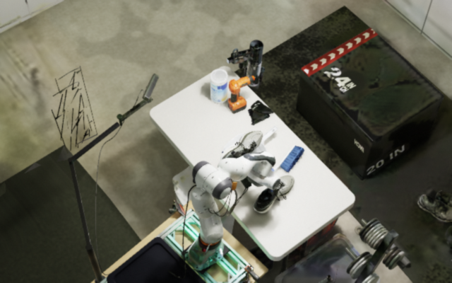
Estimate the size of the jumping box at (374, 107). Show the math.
Real span ~ 90.5 cm
Opposite edges: (325, 53), (411, 147)
Apparent span = sqrt((411 - 325)**2 + (147 - 53)**2) = 127 px
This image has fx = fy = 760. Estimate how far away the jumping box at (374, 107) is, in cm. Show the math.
Depth = focal length * real span / apparent span = 760 * 90.5 / 127 = 541.6 cm
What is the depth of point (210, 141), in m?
4.463
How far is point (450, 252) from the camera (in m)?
5.023
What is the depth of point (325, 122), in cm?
532.2
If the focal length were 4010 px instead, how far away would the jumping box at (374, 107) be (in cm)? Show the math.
Depth = focal length * real span / apparent span = 4010 * 90.5 / 127 = 2857.5 cm
